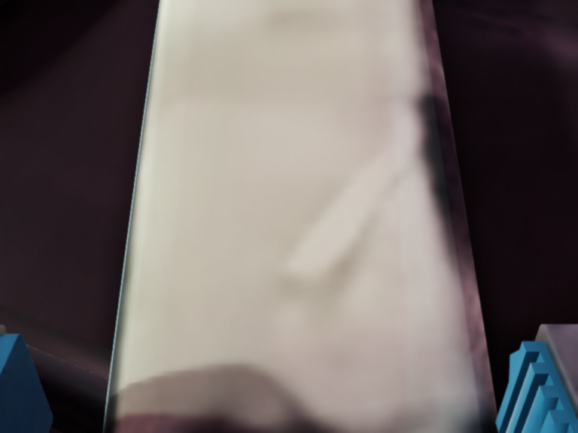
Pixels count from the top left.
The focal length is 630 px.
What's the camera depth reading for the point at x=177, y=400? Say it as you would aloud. Eleven centimetres.
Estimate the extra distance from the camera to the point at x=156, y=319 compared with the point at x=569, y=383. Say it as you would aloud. Three centimetres.
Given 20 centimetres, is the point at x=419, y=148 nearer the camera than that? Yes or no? Yes.
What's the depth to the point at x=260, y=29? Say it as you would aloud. Fifteen centimetres.
